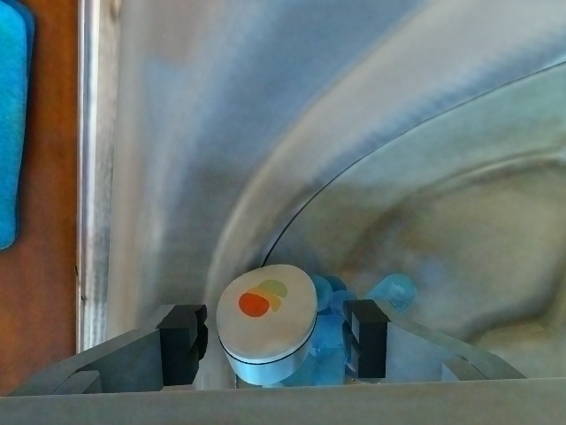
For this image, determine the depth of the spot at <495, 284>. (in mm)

116 millimeters.

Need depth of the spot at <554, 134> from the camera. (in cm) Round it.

8 centimeters.

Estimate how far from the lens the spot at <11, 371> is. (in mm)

145 millimeters.

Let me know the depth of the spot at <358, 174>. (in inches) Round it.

3 inches.

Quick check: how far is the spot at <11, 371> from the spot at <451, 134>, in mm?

254 millimeters.

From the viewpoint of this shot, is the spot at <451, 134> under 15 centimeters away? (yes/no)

Yes.

